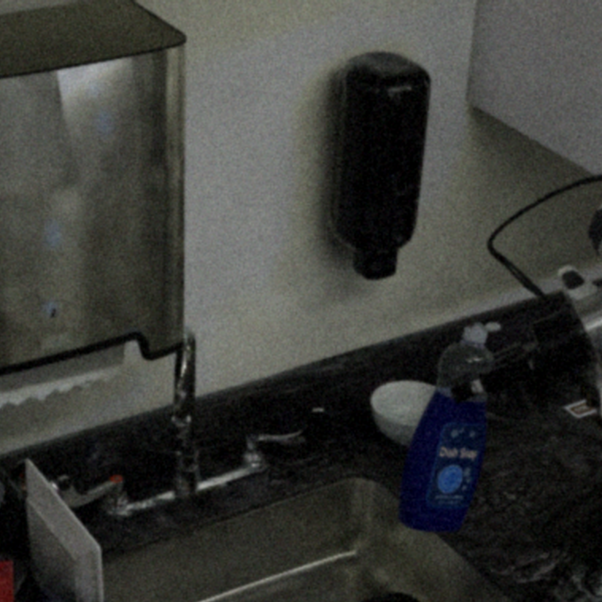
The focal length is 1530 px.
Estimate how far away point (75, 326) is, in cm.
165.2
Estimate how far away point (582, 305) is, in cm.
187.3
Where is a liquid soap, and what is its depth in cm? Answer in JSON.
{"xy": [440, 439], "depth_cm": 190.2}
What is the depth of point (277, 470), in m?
2.13
